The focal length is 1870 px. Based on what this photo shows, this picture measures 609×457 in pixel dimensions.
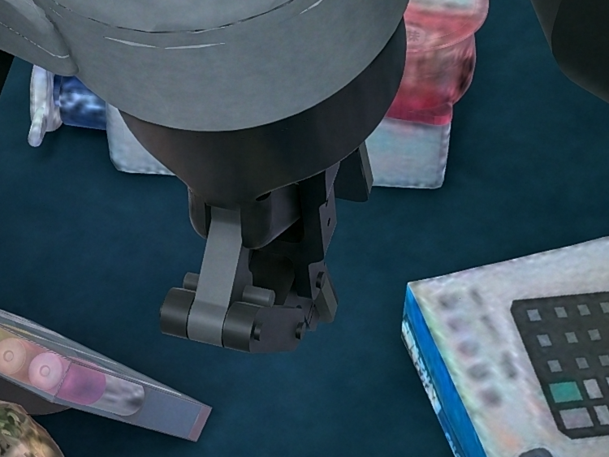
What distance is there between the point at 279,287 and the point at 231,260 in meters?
0.054

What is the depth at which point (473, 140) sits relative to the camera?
869 mm

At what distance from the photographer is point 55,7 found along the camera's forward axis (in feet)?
1.237

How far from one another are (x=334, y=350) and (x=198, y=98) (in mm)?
395

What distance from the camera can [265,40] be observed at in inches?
14.80

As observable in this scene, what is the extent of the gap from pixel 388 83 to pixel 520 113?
1.457ft

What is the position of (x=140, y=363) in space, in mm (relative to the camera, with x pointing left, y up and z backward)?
(68, -56, -774)

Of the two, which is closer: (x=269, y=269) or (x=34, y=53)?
(x=34, y=53)

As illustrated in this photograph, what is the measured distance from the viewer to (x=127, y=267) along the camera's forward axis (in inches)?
31.96

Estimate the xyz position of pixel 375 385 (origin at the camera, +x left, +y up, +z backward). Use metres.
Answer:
(-0.029, -0.064, -0.766)

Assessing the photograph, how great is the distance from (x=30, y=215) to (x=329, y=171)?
373mm

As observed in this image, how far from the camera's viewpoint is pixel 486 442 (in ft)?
2.304

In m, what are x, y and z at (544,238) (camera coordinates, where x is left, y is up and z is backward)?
(-0.106, -0.004, -0.825)

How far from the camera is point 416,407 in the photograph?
0.758 m

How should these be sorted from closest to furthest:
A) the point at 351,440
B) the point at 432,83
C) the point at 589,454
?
the point at 589,454 → the point at 351,440 → the point at 432,83

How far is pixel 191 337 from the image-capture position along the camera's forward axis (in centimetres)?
47.6

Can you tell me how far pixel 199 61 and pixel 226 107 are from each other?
0.85 inches

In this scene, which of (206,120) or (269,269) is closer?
(206,120)

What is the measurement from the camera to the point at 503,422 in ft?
2.326

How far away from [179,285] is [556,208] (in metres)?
0.173

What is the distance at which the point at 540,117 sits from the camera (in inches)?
34.67

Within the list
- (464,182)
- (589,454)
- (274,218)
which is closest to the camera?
(274,218)

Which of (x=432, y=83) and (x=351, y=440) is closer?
(x=351, y=440)
